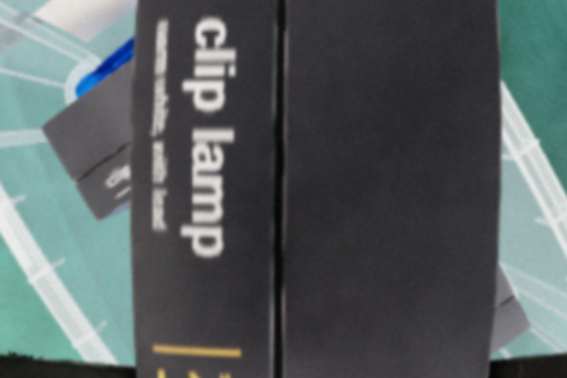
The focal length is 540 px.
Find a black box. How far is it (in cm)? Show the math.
Location: (359, 186)
Endpoints: (132, 281), (496, 281)
Apparent size = 496 − 132 = 364 px
True size ≈ 5.1 cm
Distance from the camera = focal length × true size ÷ apparent size = 540 × 5.1 ÷ 364 = 7.6 cm
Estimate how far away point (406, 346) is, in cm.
7.1
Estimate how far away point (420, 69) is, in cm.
7.1
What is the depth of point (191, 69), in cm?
7.1
